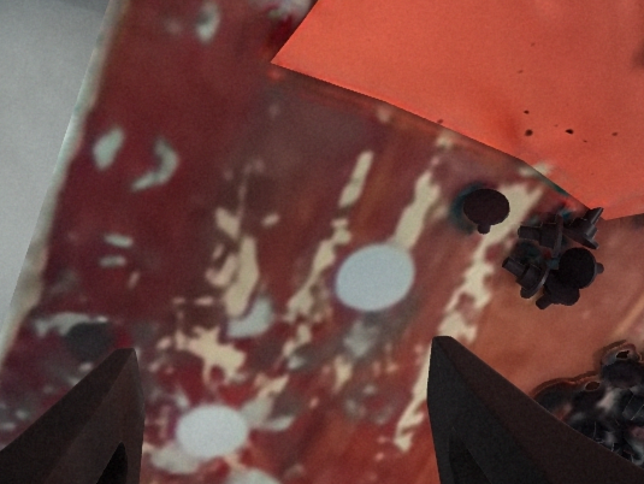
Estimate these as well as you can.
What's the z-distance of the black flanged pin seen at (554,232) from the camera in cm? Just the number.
22.7
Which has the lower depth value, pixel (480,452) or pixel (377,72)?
pixel (480,452)
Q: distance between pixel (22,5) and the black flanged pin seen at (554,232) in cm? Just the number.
27.2
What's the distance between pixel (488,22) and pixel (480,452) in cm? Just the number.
12.2
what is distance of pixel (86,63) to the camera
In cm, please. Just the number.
34.5
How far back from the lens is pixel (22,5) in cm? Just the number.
33.6
